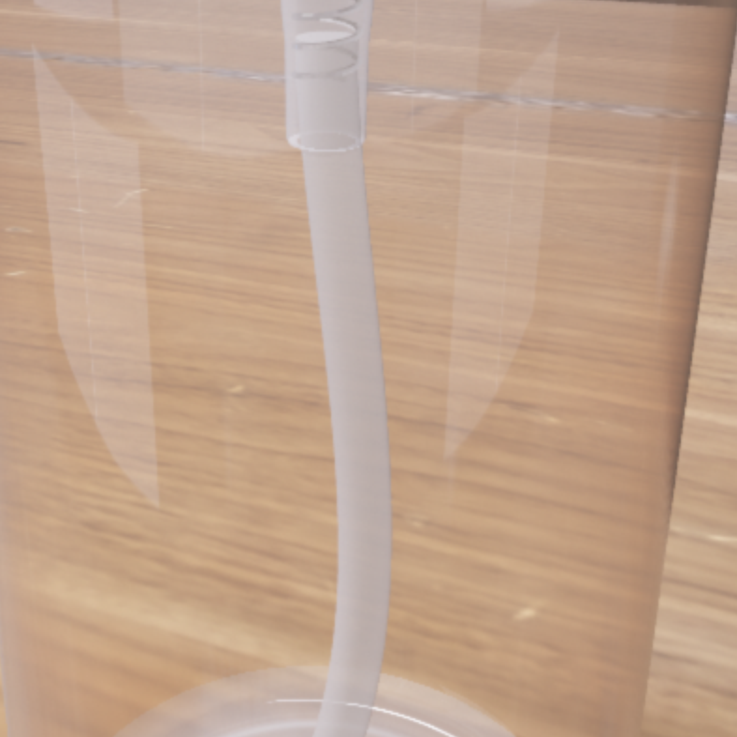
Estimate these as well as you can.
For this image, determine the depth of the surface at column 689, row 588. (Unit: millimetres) 213 mm
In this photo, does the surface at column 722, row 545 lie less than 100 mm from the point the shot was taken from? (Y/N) N
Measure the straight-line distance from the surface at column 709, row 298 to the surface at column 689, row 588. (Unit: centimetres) 12.9 cm
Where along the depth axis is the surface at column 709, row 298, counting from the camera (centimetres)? 32.4 cm
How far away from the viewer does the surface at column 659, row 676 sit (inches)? 7.6 in
